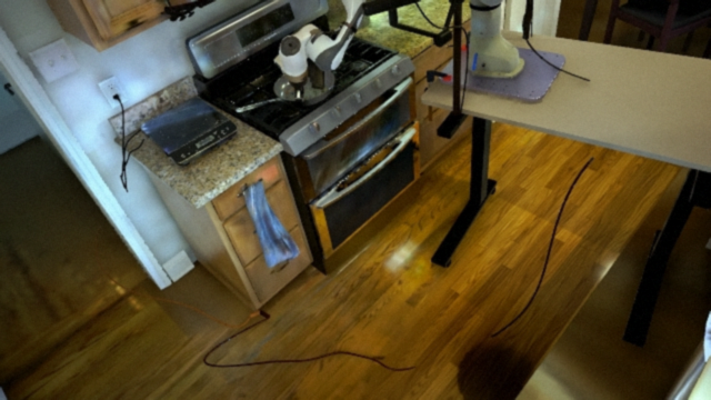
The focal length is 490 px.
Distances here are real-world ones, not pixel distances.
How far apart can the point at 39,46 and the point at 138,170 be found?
67.1 cm

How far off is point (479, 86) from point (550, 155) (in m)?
1.353

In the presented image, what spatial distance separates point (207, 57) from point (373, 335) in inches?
57.45

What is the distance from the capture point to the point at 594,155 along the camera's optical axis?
2968mm

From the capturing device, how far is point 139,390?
89.82 inches

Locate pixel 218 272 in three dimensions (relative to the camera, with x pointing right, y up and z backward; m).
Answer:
(-0.712, -0.378, -2.558)

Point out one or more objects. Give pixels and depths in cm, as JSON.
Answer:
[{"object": "black kitchen appliance", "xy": [191, 140], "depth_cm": 195.2}, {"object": "blue towel", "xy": [270, 228], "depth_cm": 208.6}, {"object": "oven door", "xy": [391, 118], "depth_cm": 234.6}]

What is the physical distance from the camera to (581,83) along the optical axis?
1840mm

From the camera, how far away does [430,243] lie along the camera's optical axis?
265.8 centimetres

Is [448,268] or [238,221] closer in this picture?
[238,221]

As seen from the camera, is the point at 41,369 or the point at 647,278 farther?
the point at 41,369

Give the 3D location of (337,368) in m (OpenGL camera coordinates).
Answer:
(-0.083, -0.760, -2.227)

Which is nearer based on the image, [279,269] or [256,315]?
[279,269]

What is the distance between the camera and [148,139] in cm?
211.0

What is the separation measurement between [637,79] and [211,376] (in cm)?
216.8

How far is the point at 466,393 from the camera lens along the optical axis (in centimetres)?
206.9

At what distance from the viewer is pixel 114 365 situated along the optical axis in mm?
2394

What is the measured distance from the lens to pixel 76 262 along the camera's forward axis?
9.575 ft
